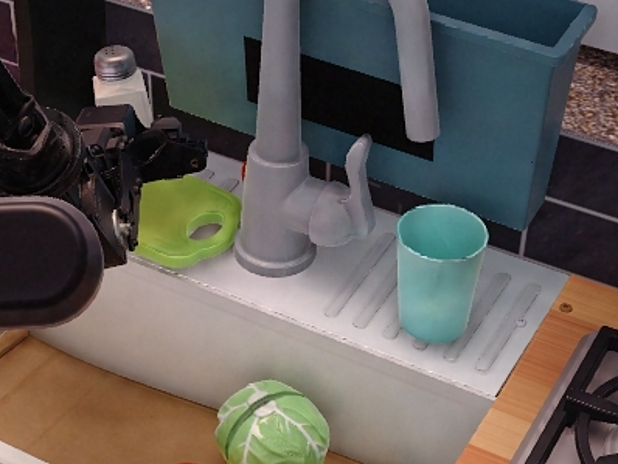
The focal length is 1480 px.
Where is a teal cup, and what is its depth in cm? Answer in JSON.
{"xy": [438, 242], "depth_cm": 82.0}
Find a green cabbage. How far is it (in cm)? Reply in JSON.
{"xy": [241, 401], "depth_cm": 82.7}
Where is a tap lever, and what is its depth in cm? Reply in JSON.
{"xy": [333, 224], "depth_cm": 82.3}
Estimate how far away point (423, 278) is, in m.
0.78
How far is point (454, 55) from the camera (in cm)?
75.8
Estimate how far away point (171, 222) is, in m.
0.89
